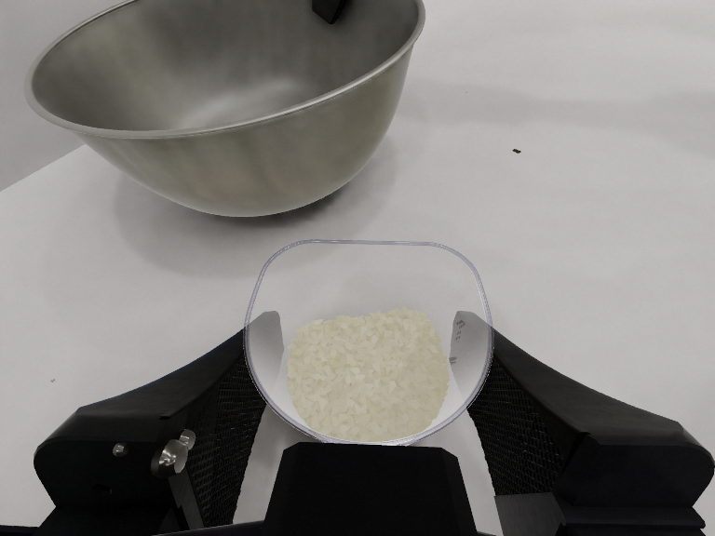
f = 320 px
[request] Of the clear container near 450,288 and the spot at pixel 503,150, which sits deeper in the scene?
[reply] The spot at pixel 503,150 is the farther one.
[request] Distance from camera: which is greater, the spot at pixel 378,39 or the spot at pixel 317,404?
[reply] The spot at pixel 378,39 is deeper.
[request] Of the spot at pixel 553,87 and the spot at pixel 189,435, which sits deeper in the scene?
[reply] It would be the spot at pixel 553,87.
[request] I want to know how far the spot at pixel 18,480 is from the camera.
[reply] 140 mm from the camera.
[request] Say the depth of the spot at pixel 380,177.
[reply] I'd estimate 244 mm.
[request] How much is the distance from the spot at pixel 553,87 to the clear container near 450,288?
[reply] That's roughly 308 mm.
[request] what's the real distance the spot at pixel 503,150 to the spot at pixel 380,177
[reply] Close to 104 mm.
